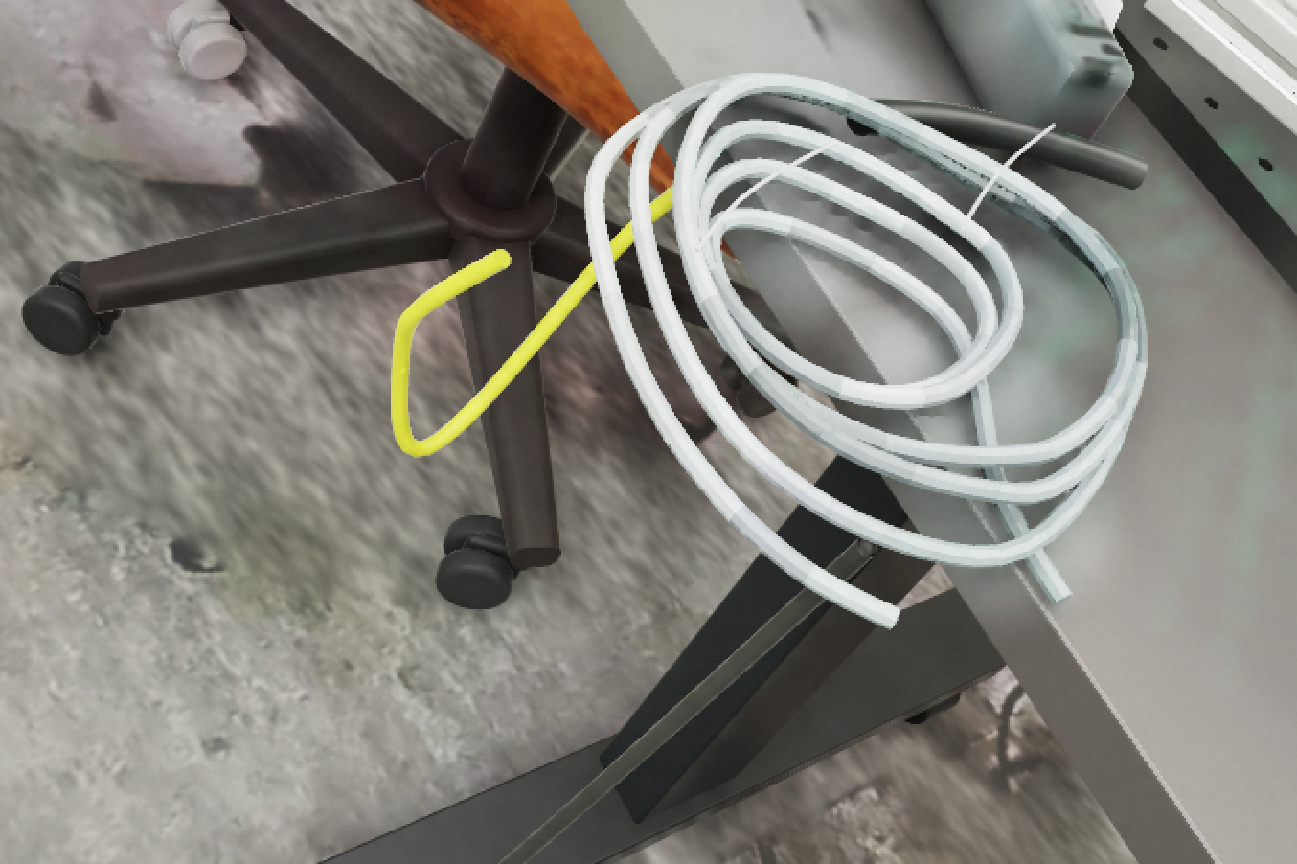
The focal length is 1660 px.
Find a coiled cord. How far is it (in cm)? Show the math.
Position in the image: (725, 90)
Edges: (586, 217), (1105, 477)
Span in the image = sqrt((1105 - 586)^2 + (477 - 217)^2) = 580 px
True span: about 13.1 cm
Depth = focal length * true span / span in the image = 1660 * 13.1 / 580 = 37.5 cm
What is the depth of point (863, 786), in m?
1.221
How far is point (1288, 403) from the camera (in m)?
0.440
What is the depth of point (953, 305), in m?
0.410
